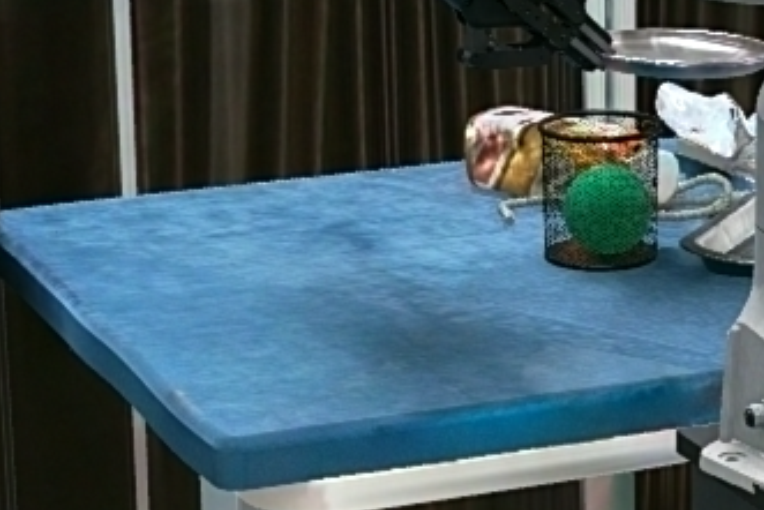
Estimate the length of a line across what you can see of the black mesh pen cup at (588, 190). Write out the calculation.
Real size ≈ 8.1 cm
Endpoints: (542, 190), (657, 190)
Size in pixels = 657 - 542 = 115 px
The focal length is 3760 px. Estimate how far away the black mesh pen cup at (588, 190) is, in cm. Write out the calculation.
Distance from the camera = focal length · real size / size in pixels = 3760 · 8.1 / 115 = 264.8 cm
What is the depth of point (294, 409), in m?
2.36
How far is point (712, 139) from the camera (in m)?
2.87
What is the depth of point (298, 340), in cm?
250.2
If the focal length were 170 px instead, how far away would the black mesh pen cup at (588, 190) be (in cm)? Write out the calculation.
Distance from the camera = focal length · real size / size in pixels = 170 · 8.1 / 115 = 12.0 cm
